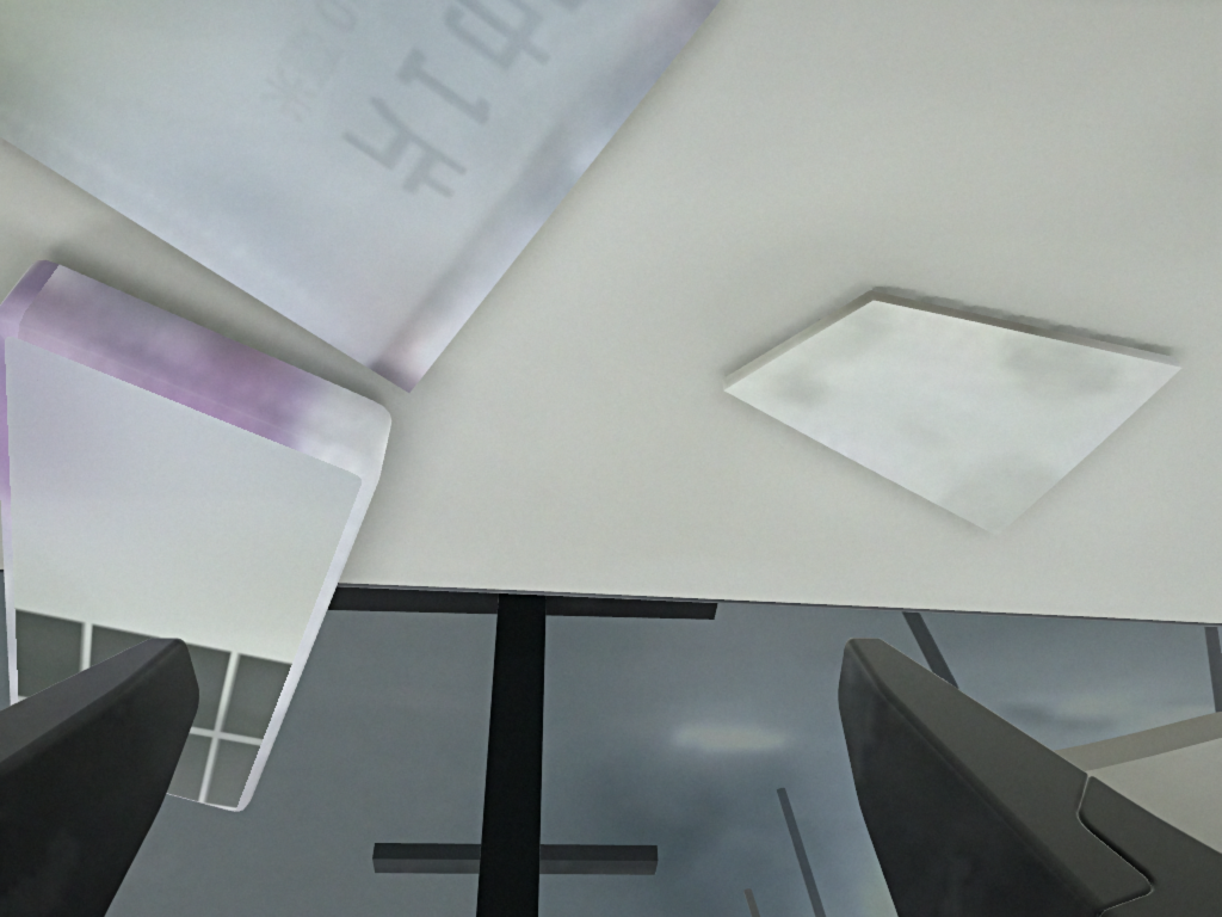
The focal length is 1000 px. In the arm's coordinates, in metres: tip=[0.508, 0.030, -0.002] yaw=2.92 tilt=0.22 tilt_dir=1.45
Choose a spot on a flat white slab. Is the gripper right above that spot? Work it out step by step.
Flat white slab: at (992, 398)
Spot straight below the gripper: (538, 299)
Gap right in the image ≈ 0.086 m
Gap up in the image ≈ -0.019 m
Image right, in the arm's axes = (cos(yaw), sin(yaw)) = (cos(2.92), sin(2.92)) = (-0.976, 0.220)
Image up, in the arm's axes = (-sin(yaw), cos(yaw)) = (-0.220, -0.976)
Move = gap right × image right + gap up × image up = 0.086 × (-0.976, 0.220) + (-0.019) × (-0.220, -0.976) = (-0.080, 0.037) m
Goal = tip + move = (0.508, 0.030) + (-0.080, 0.037) = (0.428, 0.067) m
Length of the move = √((-0.080)² + 0.037²) = 0.088 m
Lined up (within 0.02 m)? 0.088 ≥ 0.02, so no
